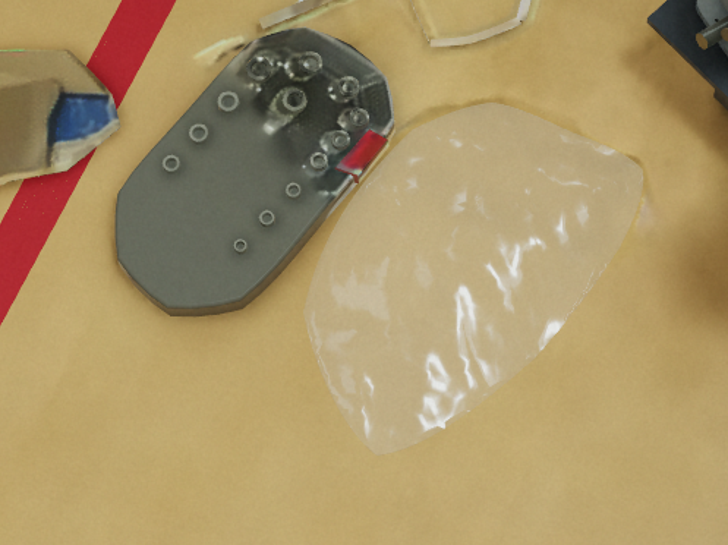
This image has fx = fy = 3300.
the cardboard offcut located at (x=52, y=101) camera range - 3.32 m
lens-to-crumpled clear bag located at (x=463, y=194) distance - 3.25 m
dist the dark grey octagonal tray located at (x=189, y=216) to the surface at (x=344, y=87) - 0.20 m
distance the crumpled clear bag located at (x=463, y=194) to the surface at (x=223, y=306) - 0.26 m
the surface at (x=706, y=71) depth from viewpoint - 3.10 m
the surface at (x=122, y=18) observed depth - 3.35 m
the surface at (x=72, y=150) depth (from camera) - 3.31 m
